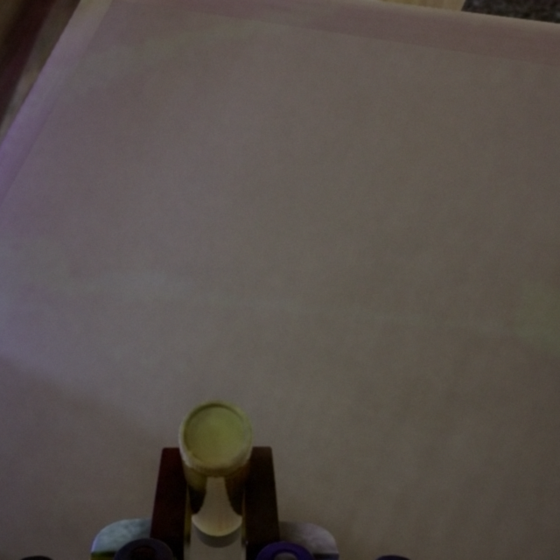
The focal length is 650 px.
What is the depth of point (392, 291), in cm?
27.7
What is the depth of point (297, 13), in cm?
34.3
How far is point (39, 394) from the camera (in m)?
0.308
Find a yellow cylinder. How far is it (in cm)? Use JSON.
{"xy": [216, 452], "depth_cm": 13.6}
